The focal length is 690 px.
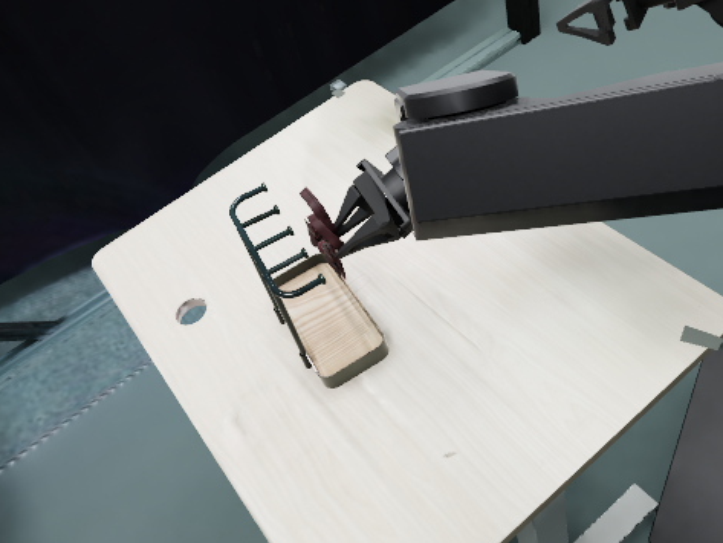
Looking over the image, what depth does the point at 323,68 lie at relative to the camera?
2172 mm

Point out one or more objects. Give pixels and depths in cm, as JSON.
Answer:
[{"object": "black hook rack", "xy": [317, 317], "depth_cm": 96.0}, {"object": "dark red bow tie", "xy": [320, 221], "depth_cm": 80.8}]

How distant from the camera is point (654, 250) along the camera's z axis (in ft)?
5.552

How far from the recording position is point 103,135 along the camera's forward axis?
1863 millimetres

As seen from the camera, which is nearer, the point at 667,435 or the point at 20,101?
the point at 667,435

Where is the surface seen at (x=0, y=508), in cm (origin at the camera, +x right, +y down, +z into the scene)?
(-87.2, 57.4, 170.7)

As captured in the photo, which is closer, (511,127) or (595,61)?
(511,127)

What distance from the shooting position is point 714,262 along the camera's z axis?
5.337ft

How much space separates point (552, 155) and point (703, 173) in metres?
0.089

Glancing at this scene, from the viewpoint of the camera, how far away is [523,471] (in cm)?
75.9

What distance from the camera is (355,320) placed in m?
0.940

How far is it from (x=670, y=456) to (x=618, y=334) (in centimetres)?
68.7

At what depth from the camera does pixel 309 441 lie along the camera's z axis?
0.852m

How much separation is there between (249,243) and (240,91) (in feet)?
4.399

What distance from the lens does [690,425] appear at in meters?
1.147

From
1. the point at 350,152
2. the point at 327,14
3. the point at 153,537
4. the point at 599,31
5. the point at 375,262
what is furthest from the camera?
the point at 327,14

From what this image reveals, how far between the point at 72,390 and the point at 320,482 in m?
1.299

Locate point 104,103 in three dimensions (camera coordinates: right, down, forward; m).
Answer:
(-0.679, -0.445, 1.850)
